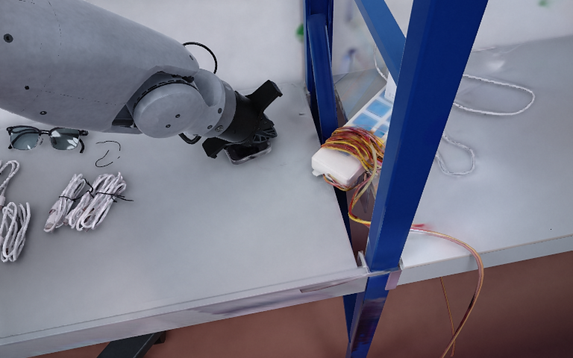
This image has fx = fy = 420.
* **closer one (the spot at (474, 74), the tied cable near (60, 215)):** tied cable near (60, 215)
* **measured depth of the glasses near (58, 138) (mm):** 702
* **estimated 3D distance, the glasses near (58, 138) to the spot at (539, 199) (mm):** 747
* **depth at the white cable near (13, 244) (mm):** 596
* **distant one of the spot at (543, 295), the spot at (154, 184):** spot at (543, 295)
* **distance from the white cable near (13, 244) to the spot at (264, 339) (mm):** 801
